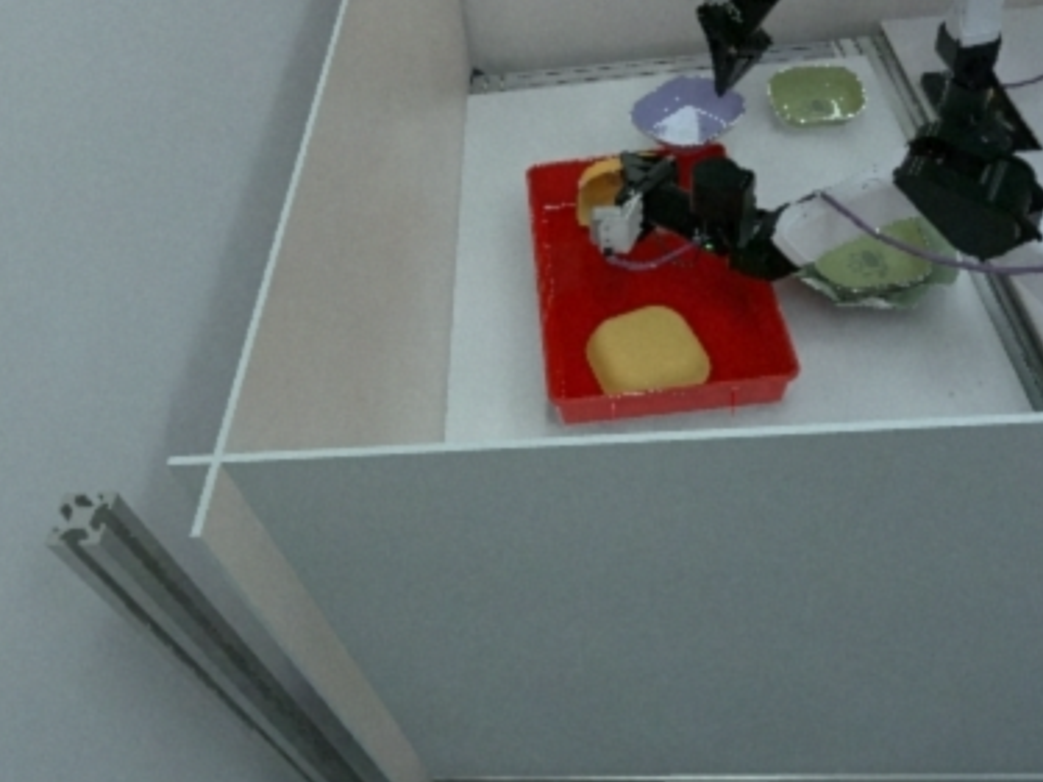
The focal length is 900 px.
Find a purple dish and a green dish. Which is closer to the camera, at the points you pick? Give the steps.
Purple dish: pixel (674, 112), depth ≈ 133.7 cm
Green dish: pixel (802, 90), depth ≈ 149.7 cm
Comparison: 133.7 < 149.7
Closer to the camera: purple dish
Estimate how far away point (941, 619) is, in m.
0.598
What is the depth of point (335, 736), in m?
0.984
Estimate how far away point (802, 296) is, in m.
1.202
